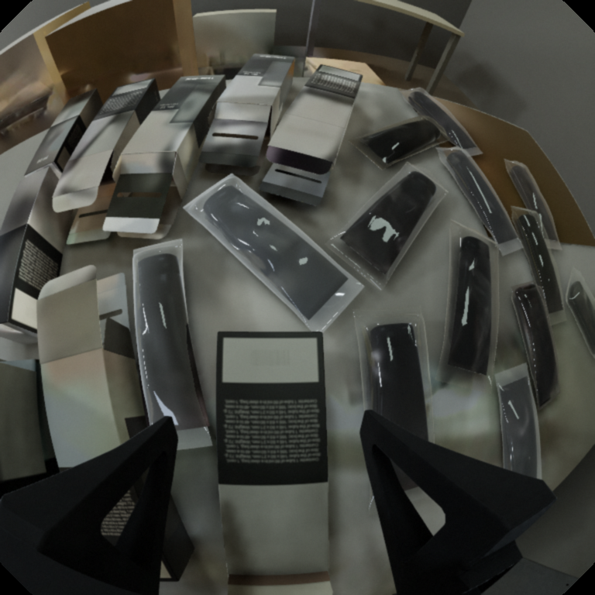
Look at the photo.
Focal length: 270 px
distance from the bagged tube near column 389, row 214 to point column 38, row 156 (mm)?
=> around 390 mm
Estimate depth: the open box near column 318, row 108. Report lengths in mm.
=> around 243 mm
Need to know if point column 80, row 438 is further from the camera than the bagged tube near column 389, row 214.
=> nope
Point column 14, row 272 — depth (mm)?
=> around 137 mm
